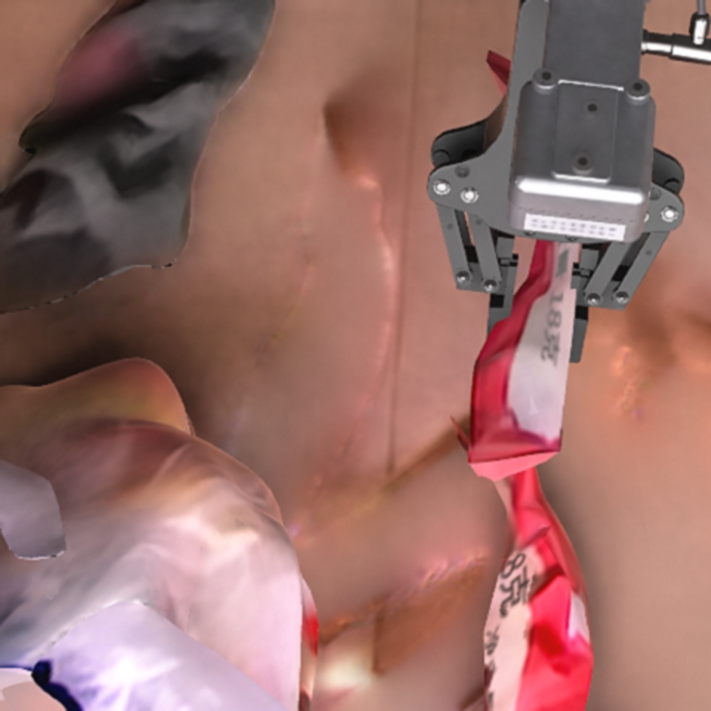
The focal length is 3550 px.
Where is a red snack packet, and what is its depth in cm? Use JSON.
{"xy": [532, 593], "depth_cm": 132.3}
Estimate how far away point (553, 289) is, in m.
1.265
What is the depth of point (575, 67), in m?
1.105
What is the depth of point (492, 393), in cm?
125.0
